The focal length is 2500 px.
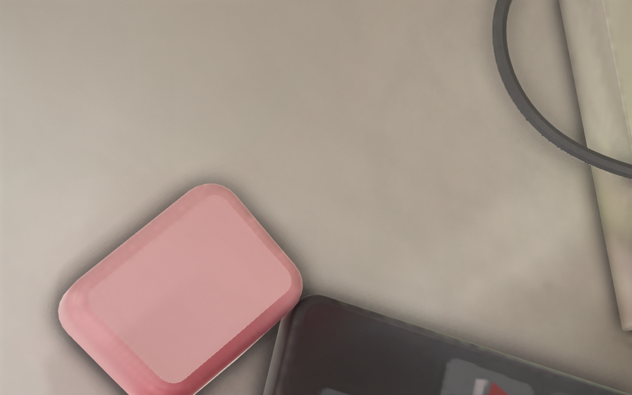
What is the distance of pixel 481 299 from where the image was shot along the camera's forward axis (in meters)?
0.634

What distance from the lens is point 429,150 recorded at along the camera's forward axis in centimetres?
64.2

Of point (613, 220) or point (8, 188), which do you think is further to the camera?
point (613, 220)

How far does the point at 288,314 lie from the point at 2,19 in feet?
0.332

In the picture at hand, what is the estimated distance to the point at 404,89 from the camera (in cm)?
64.5

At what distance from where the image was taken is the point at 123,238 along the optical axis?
1.996ft

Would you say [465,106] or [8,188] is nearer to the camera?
[8,188]

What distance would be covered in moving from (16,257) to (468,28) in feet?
0.454

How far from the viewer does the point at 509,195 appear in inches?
25.40

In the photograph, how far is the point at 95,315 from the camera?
0.583 m

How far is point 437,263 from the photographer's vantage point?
63.3 cm

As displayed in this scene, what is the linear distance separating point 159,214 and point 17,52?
0.055m

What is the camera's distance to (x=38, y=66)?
61.4cm

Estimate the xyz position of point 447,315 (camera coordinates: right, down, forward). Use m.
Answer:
(0.033, 0.030, 0.630)

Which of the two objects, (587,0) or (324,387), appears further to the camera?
(587,0)

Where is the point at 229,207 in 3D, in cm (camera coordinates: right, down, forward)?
(-2.1, 0.2, 60.1)

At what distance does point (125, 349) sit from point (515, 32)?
14.7 cm
